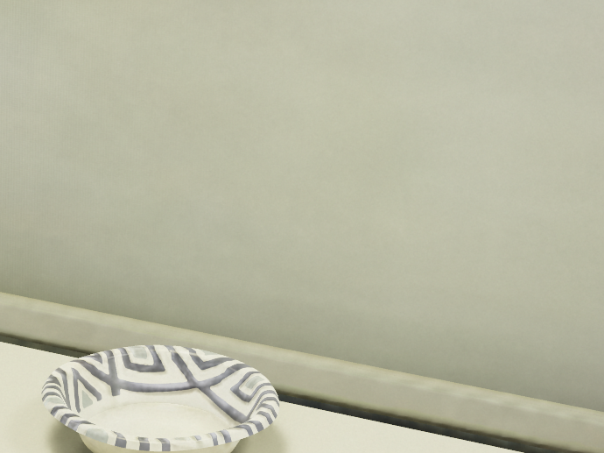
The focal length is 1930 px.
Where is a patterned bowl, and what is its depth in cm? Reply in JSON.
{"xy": [122, 402], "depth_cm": 129.2}
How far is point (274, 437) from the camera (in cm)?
126.9
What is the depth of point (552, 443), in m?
1.341
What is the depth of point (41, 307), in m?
1.467
